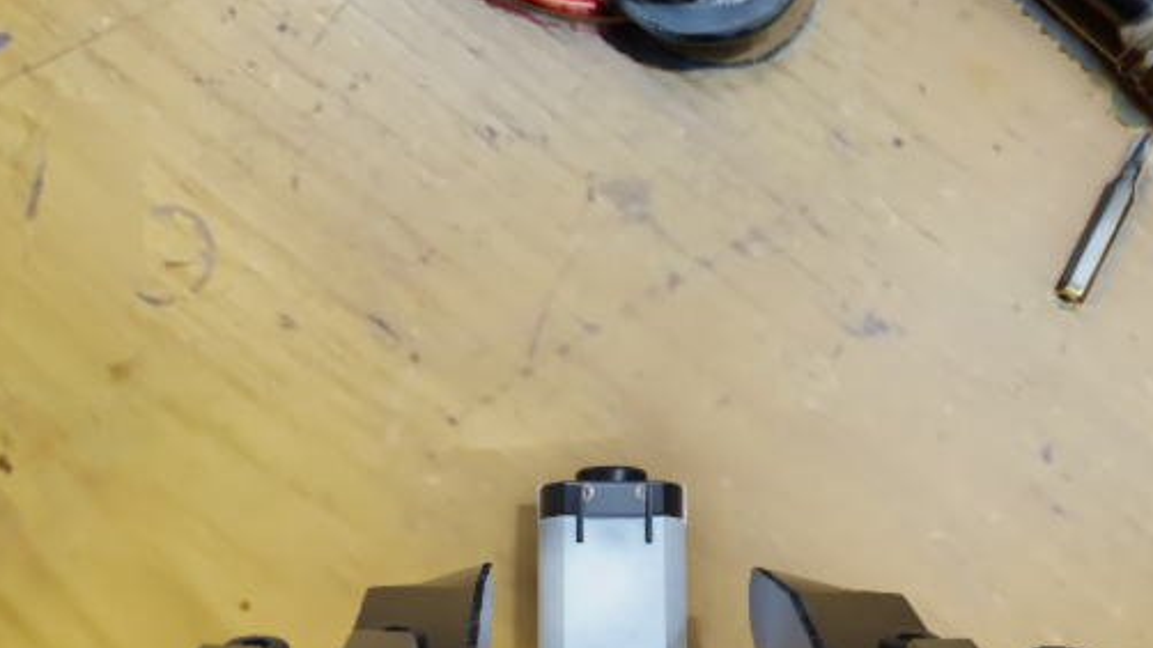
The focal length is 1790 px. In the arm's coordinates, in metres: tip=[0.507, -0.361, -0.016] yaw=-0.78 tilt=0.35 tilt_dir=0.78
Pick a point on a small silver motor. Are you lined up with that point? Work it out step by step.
Small silver motor: pixel (635, 527)
Going straight down, the gripper lands at: (619, 591)
Gap right in the picture ≈ 0.002 m
Gap up in the picture ≈ 0.009 m
Picture right, in the arm's axes = (cos(yaw), sin(yaw)) = (cos(-0.78), sin(-0.78)) = (0.711, -0.703)
Picture up, in the arm's axes = (-sin(yaw), cos(yaw)) = (0.703, 0.711)
Move = gap right · picture right + gap up · picture up = 0.002 · (0.711, -0.703) + 0.009 · (0.703, 0.711) = (0.008, 0.005) m
Target = tip + move = (0.507, -0.361) + (0.008, 0.005) = (0.515, -0.356) m
Distance to move = √(0.008² + 0.005²) = 0.009 m
Lined up (within 0.02 m)? 0.009 < 0.02, so yes
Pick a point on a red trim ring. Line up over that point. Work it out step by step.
Red trim ring: pixel (600, 3)
Going straight down, the gripper lands at: (619, 591)
Gap right in the picture ≈ -0.003 m
Gap up in the picture ≈ 0.087 m
Picture right, in the arm's axes = (cos(yaw), sin(yaw)) = (cos(-0.78), sin(-0.78)) = (0.711, -0.703)
Picture up, in the arm's axes = (-sin(yaw), cos(yaw)) = (0.703, 0.711)
Move = gap right · picture right + gap up · picture up = -0.003 · (0.711, -0.703) + 0.087 · (0.703, 0.711) = (0.059, 0.064) m
Target = tip + move = (0.507, -0.361) + (0.059, 0.064) = (0.566, -0.297) m
Distance to move = √(0.059² + 0.064²) = 0.087 m
Lined up already (within 0.02 m)? 0.087 ≥ 0.02, so no
